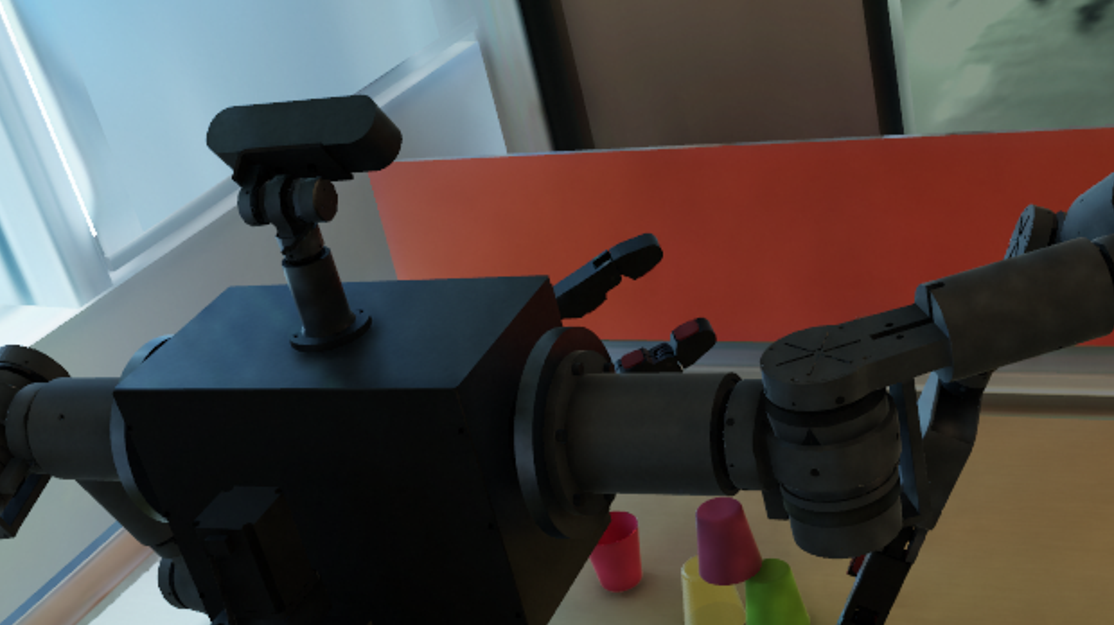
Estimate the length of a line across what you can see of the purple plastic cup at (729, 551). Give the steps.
Actual span ≈ 10.1 cm
Edge pixels: (726, 497), (731, 585)
Apparent span = sqrt((731 - 726)^2 + (585 - 497)^2) = 88 px
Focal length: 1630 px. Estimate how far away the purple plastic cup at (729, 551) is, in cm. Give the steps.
Distance = focal length * actual span / apparent span = 1630 * 10.1 / 88 = 187.1 cm
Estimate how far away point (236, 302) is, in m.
1.409
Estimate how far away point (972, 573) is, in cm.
194.7
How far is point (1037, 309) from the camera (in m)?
1.135
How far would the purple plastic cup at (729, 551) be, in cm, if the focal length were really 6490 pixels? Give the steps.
Distance = focal length * actual span / apparent span = 6490 * 10.1 / 88 = 744.9 cm
